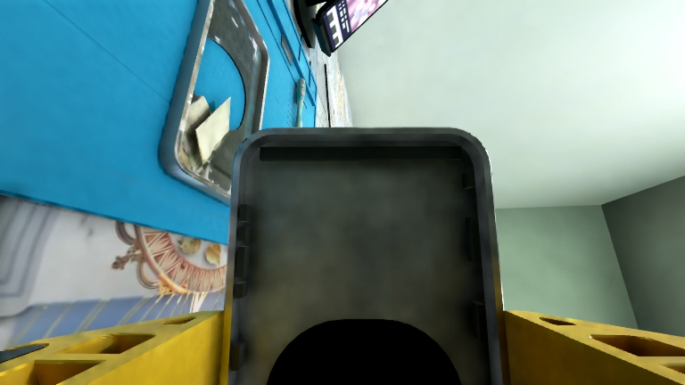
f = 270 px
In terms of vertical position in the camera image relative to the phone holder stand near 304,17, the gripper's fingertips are further down.
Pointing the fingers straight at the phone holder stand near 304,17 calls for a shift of 60 millimetres to the left and 221 millimetres up.
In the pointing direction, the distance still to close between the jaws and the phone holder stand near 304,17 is 360 millimetres.
